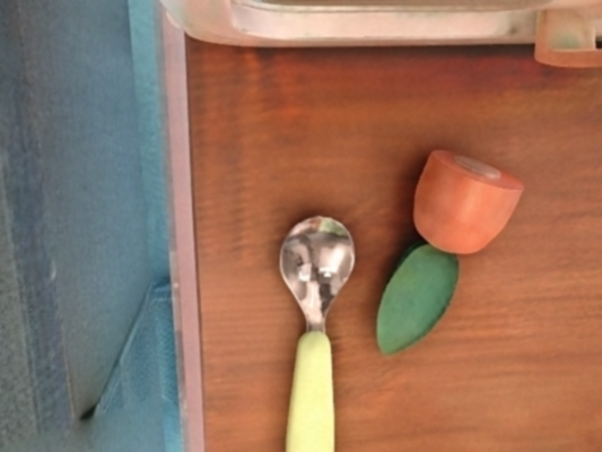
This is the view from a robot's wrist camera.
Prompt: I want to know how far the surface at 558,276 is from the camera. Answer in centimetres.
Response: Roughly 22.4 cm from the viewpoint.

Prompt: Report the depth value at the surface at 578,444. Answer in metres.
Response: The depth is 0.249 m.

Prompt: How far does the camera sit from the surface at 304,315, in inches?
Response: 8.5 in, roughly.

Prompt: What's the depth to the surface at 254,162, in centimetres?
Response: 19.7 cm from the camera.

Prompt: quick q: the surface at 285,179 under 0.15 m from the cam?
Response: no

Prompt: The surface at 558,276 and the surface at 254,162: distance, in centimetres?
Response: They're about 15.6 cm apart.

